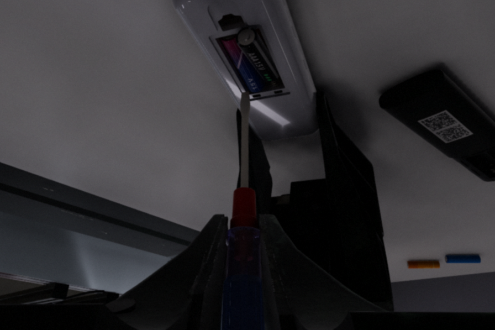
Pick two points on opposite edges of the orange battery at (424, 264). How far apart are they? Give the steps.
Physical size ≈ 4.5 cm
Edges: (407, 264), (439, 264)
Size in the image = 439 − 407 = 32 px
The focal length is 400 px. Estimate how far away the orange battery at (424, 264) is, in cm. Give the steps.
Distance from the camera = focal length × physical size ÷ size in the image = 400 × 4.5 ÷ 32 = 56.2 cm
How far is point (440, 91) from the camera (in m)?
0.226
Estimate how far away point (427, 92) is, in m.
0.226
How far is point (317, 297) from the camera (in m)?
0.076
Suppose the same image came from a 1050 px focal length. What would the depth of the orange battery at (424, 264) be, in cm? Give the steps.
Distance from the camera = focal length × physical size ÷ size in the image = 1050 × 4.5 ÷ 32 = 147.7 cm
